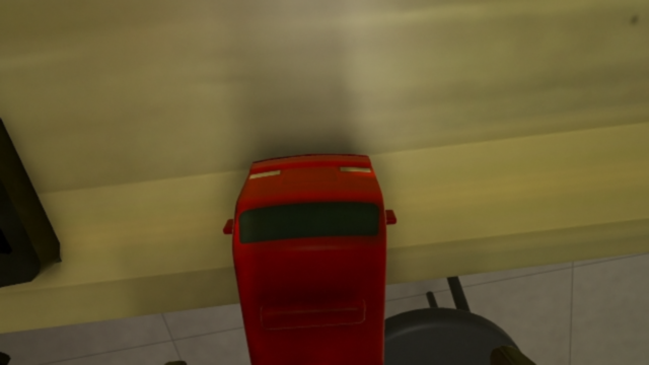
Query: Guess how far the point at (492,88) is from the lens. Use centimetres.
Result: 12
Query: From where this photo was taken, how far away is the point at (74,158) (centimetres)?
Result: 12
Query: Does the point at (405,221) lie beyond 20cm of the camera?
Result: no
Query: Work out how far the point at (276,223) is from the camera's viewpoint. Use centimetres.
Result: 9
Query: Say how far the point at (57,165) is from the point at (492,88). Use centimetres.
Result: 15
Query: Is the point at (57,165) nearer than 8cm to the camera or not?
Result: no
